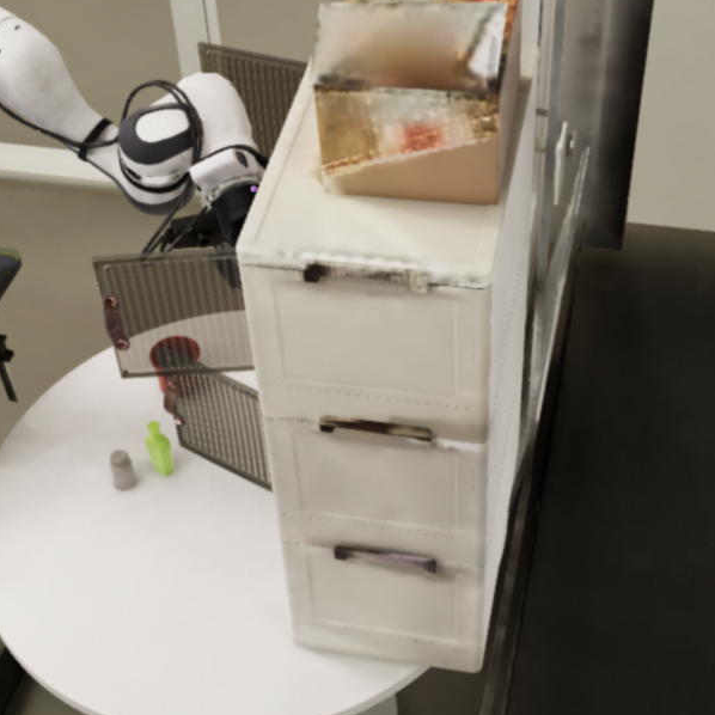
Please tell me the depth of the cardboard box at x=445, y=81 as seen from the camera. Roughly 1.58 m.
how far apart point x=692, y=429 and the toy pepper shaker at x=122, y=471 Best guess: 1.60 m.
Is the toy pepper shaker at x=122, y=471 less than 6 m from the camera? yes
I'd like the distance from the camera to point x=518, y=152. Its depth is about 1.76 m.
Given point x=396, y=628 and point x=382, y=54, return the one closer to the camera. That would be point x=382, y=54.
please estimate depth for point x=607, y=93 3.57 m from the camera.
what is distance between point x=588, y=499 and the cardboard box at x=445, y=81 Roughly 1.92 m in a straight line.
